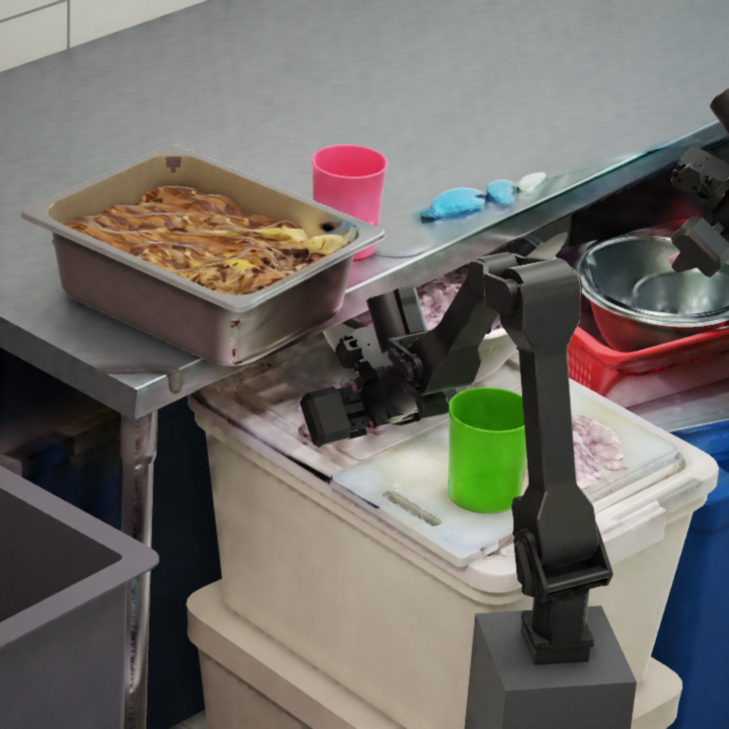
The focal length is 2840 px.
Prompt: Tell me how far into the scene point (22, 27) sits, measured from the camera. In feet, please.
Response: 12.1 feet

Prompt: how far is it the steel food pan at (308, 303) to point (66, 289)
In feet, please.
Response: 0.9 feet

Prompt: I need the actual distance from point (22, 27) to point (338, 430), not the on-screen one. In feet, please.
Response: 2.7 feet

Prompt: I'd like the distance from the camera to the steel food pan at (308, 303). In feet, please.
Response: 10.2 feet

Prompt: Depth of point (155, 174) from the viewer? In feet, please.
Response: 10.7 feet

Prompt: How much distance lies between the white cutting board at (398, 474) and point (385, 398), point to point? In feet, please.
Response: 0.4 feet

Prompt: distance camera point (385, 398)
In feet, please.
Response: 10.4 feet

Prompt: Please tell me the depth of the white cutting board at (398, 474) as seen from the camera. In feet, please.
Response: 10.6 feet

